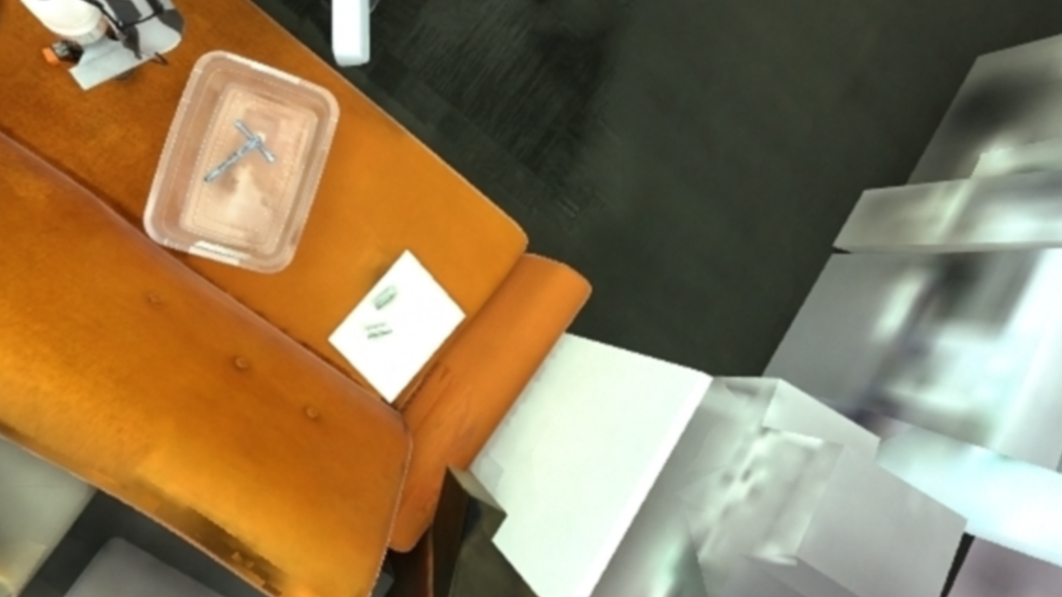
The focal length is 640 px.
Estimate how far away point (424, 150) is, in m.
1.591
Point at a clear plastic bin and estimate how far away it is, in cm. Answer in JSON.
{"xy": [264, 204], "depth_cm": 141.8}
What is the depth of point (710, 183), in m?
2.379
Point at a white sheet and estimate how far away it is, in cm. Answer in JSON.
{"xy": [376, 357], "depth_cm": 152.7}
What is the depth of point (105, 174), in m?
1.328
